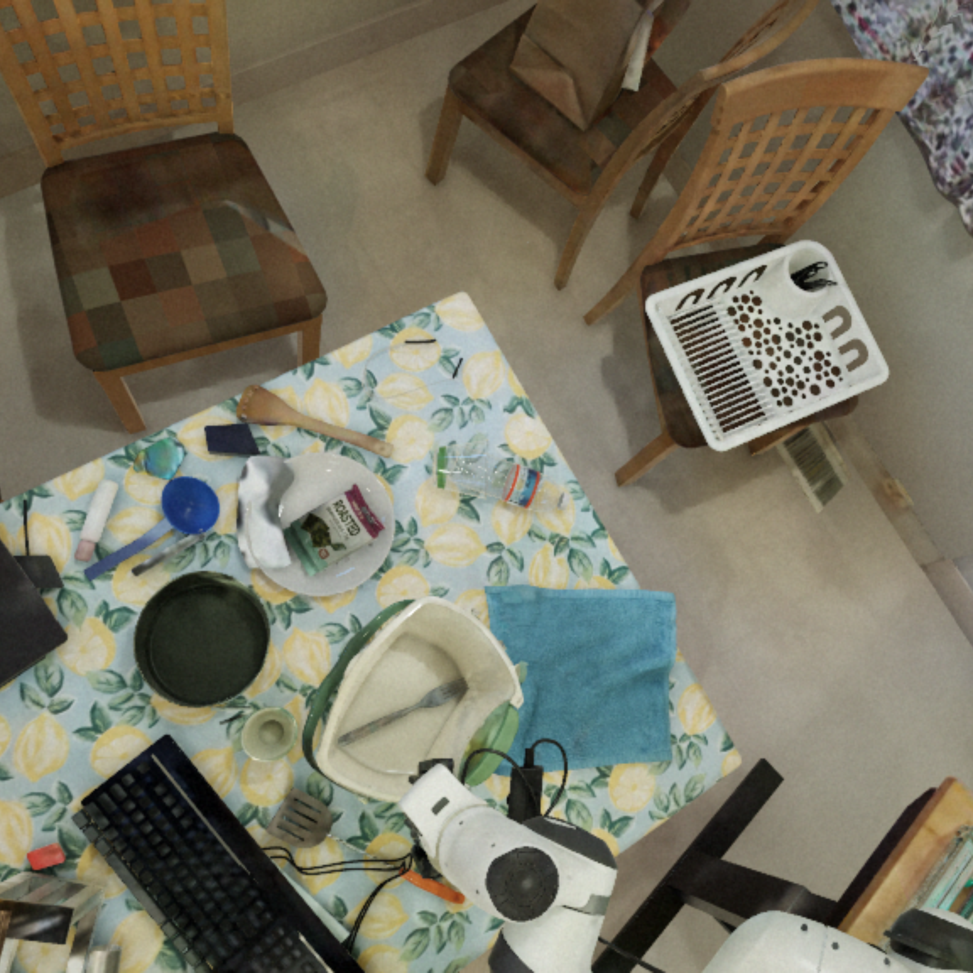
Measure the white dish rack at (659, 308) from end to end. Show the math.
Real size ≈ 34.8 cm
Edges: (734, 265), (801, 418)
Size in the image = √((801 - 734)² + (418 - 265)²) = 167 px
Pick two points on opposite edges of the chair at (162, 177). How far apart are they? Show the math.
Real size ≈ 39.6 cm
Edges: (45, 218), (249, 148)
Size in the image = √((249 - 45)² + (218 - 148)²) = 216 px
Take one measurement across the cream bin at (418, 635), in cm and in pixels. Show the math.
Real size ≈ 27.3 cm
Edges: (334, 783), (493, 635)
Size in the image = √((493 - 334)² + (783 - 635)²) = 217 px
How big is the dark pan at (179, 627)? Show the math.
Real size ≈ 19.8 cm
Edges: (184, 705), (219, 572)
Size in the image = √((219 - 184)² + (705 - 572)²) = 138 px
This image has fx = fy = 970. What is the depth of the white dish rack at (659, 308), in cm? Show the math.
Depth = focal length · real size / size in the image = 970 · 34.8 / 167 = 202.1 cm
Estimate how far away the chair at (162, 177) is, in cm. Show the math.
Depth = focal length · real size / size in the image = 970 · 39.6 / 216 = 177.8 cm
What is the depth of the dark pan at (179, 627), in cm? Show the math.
Depth = focal length · real size / size in the image = 970 · 19.8 / 138 = 139.2 cm
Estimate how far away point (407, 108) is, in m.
2.528
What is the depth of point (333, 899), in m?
1.388
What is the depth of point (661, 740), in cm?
155.5
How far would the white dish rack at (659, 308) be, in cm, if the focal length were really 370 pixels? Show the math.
Depth = focal length · real size / size in the image = 370 · 34.8 / 167 = 77.1 cm
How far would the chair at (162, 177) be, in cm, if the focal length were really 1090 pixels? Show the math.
Depth = focal length · real size / size in the image = 1090 · 39.6 / 216 = 199.8 cm
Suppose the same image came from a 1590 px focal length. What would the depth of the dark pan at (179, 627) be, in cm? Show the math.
Depth = focal length · real size / size in the image = 1590 · 19.8 / 138 = 228.1 cm
